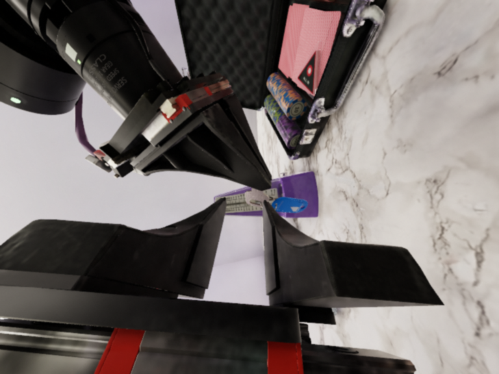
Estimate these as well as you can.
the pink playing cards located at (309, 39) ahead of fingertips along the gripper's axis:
227 millimetres
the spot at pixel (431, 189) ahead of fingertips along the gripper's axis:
11 millimetres
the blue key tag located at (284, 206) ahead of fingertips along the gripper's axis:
11 millimetres
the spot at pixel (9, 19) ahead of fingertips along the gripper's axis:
47 millimetres
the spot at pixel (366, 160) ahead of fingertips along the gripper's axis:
71 millimetres
